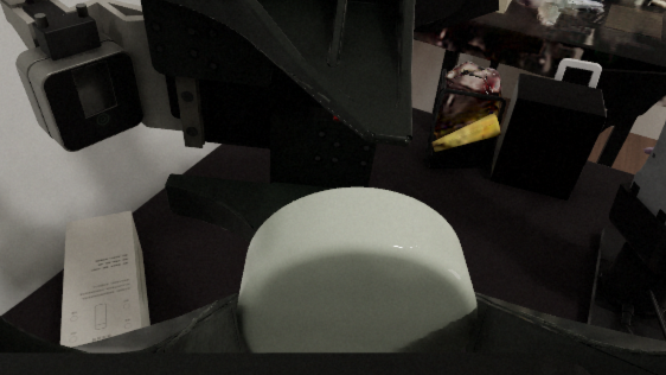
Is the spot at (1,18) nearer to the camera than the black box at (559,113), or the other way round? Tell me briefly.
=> Pretty sure it's the spot at (1,18).
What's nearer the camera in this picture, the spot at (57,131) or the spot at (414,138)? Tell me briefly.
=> The spot at (57,131) is nearer the lens.
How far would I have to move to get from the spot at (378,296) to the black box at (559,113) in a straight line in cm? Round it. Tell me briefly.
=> Best guess: 60cm.
